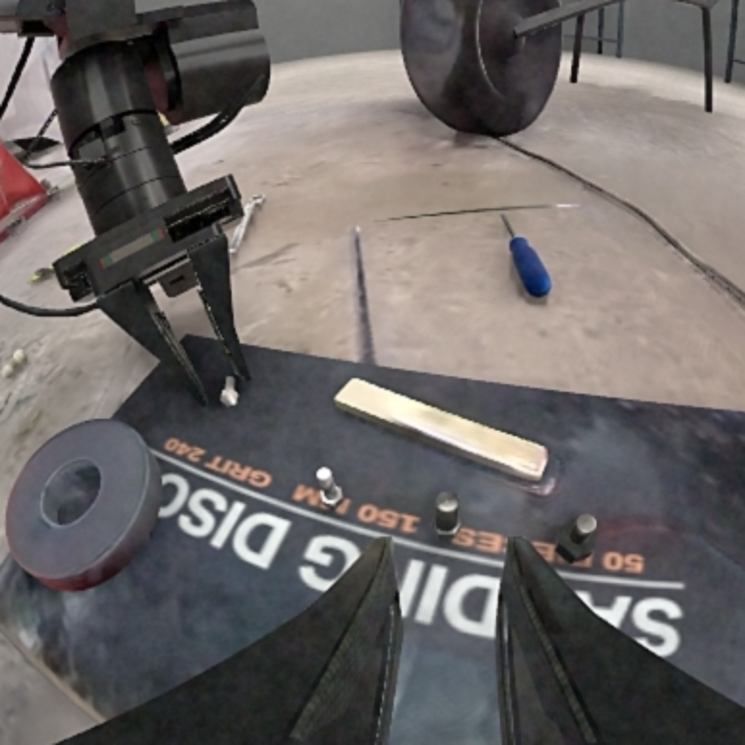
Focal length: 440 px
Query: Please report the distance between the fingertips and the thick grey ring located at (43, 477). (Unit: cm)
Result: Around 21.8 cm, I'd say.
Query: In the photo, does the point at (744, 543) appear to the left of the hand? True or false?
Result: false
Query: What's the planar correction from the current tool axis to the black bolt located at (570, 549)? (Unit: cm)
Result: The in-plane displacement from the gripper axis to the black bolt located at (570, 549) amounts to 4.7 cm to the right and 4.6 cm down.
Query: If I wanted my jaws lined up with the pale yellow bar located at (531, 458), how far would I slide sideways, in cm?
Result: 3.8 cm to the right.
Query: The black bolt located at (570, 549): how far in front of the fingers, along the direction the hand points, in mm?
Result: Close to 50 mm.
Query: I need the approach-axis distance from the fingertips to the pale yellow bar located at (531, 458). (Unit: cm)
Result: 9.5 cm more.
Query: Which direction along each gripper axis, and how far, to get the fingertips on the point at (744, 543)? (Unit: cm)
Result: In the gripper's own frame, the offset from the fingertips to the point at (744, 543) is 13.3 cm to the right, 5.6 cm down and 4.9 cm forward.
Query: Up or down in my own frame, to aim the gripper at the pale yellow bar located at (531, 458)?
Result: To aim directly at the pale yellow bar located at (531, 458), the end effector must shift, in its own frame, down.
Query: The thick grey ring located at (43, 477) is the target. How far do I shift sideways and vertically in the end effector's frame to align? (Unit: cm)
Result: Go 20.5 cm to the left and 4.7 cm down.
